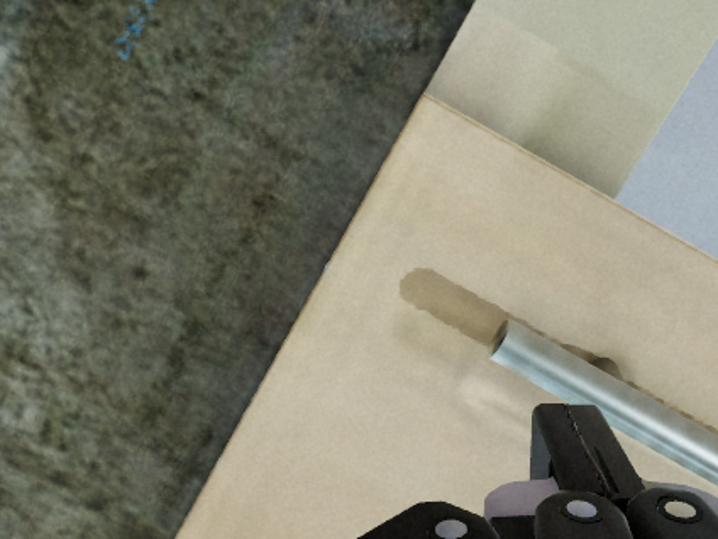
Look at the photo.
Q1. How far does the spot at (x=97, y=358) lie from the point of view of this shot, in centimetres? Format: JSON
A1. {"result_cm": 61.1}

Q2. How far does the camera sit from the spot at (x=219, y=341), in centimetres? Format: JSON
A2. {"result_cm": 60.0}

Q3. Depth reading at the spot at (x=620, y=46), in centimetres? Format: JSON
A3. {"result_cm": 26.7}

